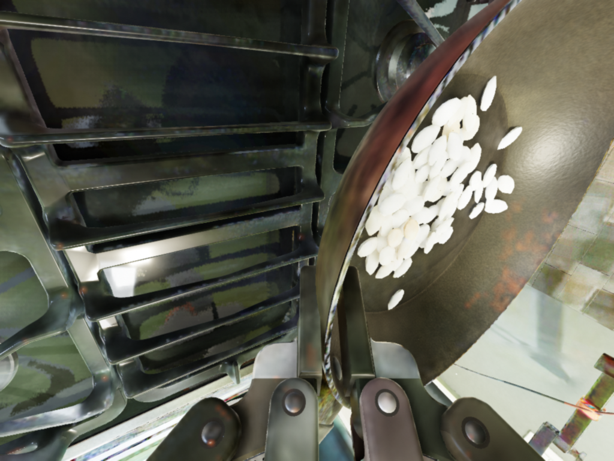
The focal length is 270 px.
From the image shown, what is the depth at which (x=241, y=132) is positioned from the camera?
19.0 cm

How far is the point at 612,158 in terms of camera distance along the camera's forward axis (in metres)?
0.499

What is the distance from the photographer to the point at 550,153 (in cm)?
16.8

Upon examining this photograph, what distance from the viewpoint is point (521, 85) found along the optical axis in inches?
5.45

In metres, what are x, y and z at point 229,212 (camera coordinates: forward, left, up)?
(0.215, 0.061, 0.014)

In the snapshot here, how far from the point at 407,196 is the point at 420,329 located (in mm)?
108

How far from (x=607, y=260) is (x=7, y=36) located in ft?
2.802

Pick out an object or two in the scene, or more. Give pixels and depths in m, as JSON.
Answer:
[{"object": "black stove grate", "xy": [28, 121], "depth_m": 0.151}, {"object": "white seeds", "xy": [390, 253], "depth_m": 0.141}]

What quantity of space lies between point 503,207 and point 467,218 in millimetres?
31

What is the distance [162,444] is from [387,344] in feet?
0.199

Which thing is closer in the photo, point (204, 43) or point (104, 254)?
point (204, 43)

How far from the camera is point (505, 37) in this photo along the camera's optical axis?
0.108 m

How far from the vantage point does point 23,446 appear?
9.88 inches

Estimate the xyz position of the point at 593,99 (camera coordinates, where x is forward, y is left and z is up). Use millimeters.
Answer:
(140, -147, 67)

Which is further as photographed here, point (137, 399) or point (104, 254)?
point (137, 399)

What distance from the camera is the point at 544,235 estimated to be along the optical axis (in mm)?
189

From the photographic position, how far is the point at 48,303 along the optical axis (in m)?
0.203

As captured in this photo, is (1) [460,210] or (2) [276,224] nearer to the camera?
(1) [460,210]
